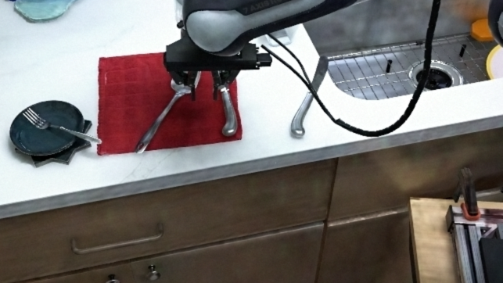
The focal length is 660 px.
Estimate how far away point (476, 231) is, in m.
1.222
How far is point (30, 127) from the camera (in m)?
1.184
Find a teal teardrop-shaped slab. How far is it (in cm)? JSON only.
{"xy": [49, 6], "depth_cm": 144.4}
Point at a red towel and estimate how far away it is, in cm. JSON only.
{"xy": [136, 85], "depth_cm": 126.6}
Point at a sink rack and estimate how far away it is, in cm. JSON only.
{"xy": [388, 67], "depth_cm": 162.7}
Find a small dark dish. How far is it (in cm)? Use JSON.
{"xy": [19, 134], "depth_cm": 117.1}
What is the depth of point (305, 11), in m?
0.770
